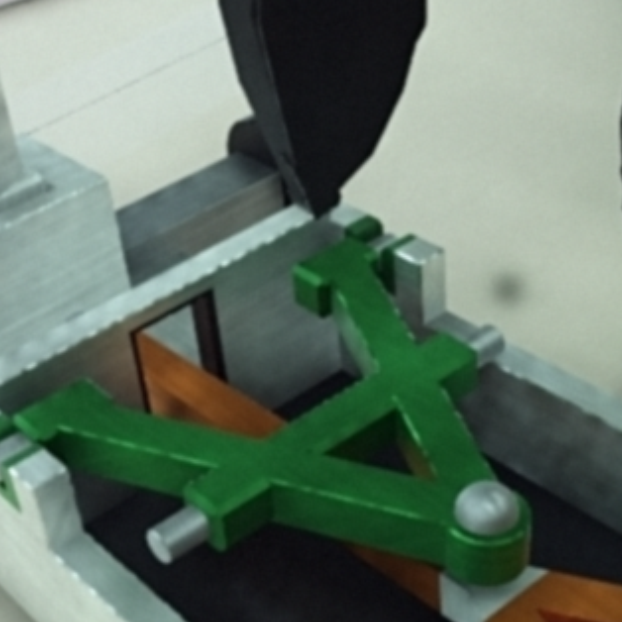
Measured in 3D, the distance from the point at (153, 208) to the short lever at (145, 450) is 12 cm.
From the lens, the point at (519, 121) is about 34 cm away.
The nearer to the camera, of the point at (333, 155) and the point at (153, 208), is the point at (333, 155).
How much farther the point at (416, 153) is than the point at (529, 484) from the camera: 12 cm.
